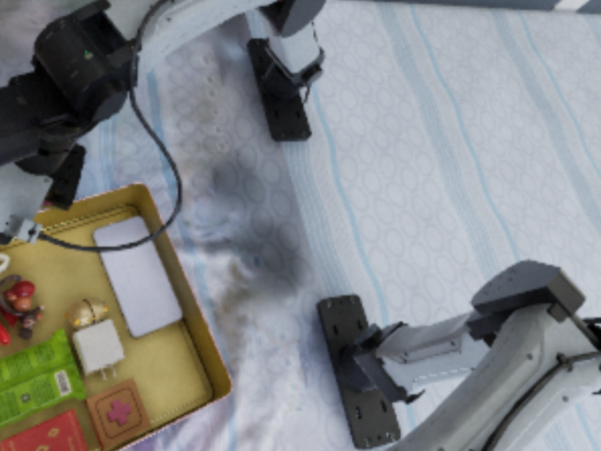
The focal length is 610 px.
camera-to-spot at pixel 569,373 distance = 448 mm
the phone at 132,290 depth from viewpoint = 792 mm
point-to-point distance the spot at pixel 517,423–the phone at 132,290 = 512 mm
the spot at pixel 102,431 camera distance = 709 mm
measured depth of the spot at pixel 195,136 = 931 mm
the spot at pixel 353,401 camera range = 861 mm
